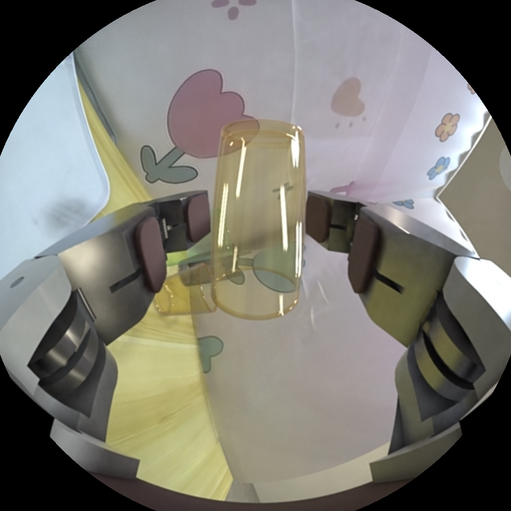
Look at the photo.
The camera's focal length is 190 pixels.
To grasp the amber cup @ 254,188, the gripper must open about 66 mm.
